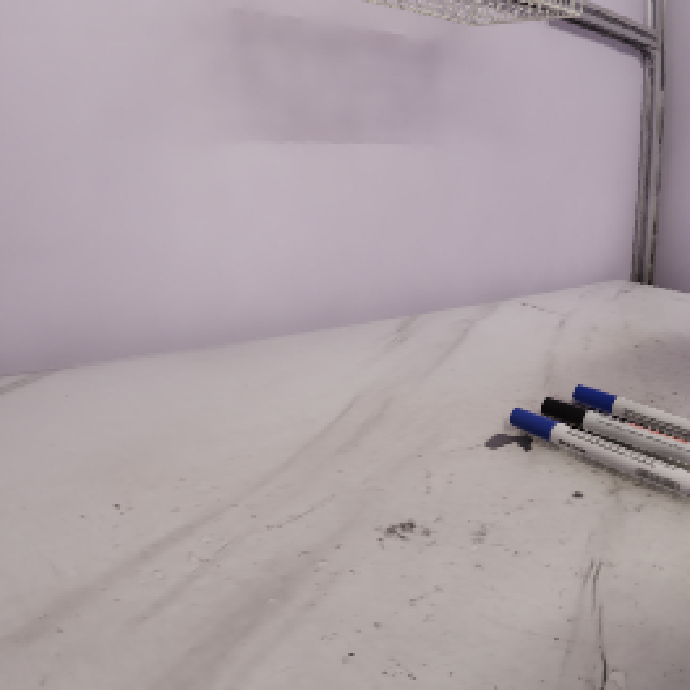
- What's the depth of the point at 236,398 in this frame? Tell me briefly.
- It's about 0.449 m away.
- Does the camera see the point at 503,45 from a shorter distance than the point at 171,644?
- no
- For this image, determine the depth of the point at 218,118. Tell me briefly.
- Around 0.508 m.
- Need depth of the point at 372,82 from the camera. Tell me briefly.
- It's about 0.580 m away.
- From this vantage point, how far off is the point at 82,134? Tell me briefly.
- The point at 82,134 sits about 0.449 m away.
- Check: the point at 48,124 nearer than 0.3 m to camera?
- no
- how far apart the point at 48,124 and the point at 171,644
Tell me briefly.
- Straight line: 0.384 m.
